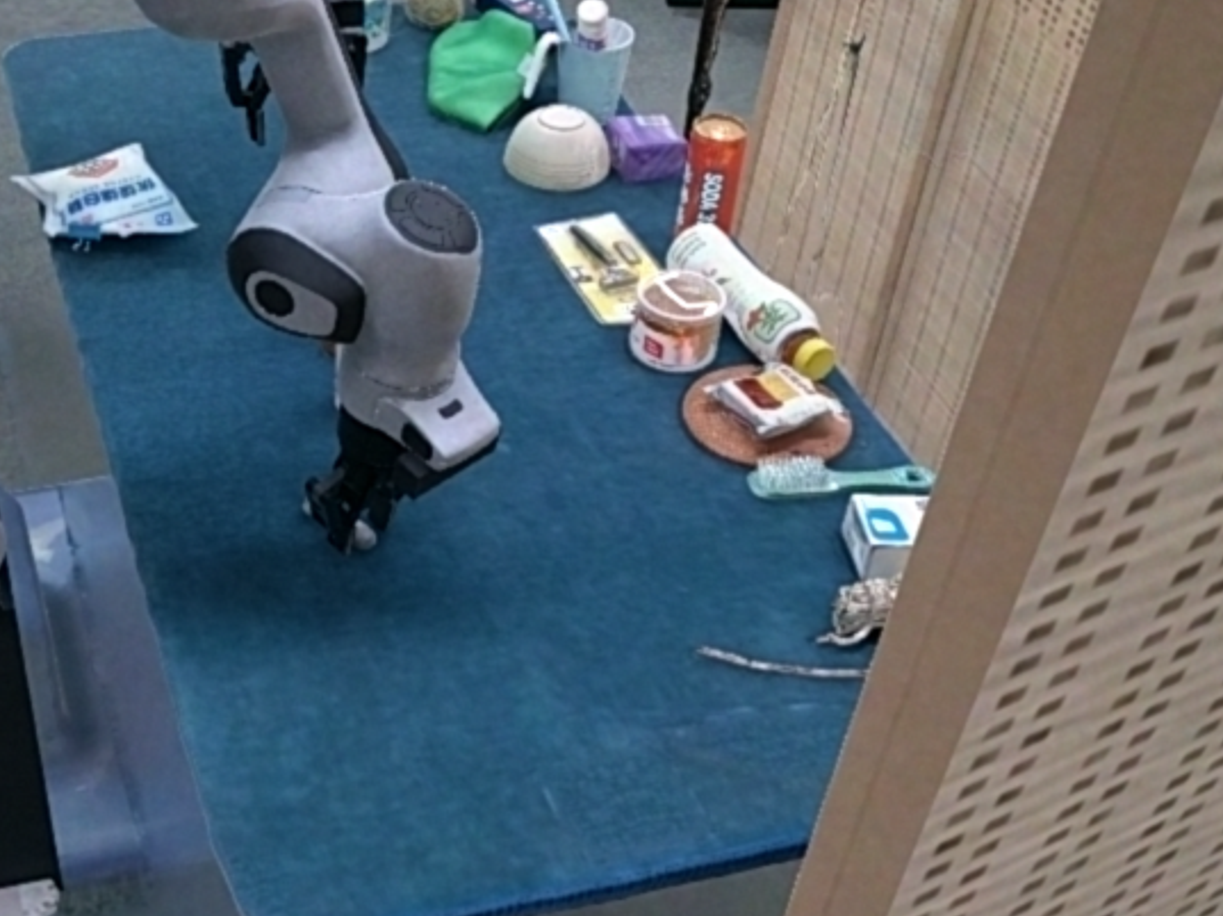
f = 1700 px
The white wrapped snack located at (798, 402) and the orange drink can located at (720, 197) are twenty-nine centimetres apart.
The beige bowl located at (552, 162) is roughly eleven centimetres across.
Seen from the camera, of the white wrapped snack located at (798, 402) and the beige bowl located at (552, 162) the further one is the beige bowl.
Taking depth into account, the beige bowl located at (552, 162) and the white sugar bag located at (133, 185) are forty-six centimetres apart.
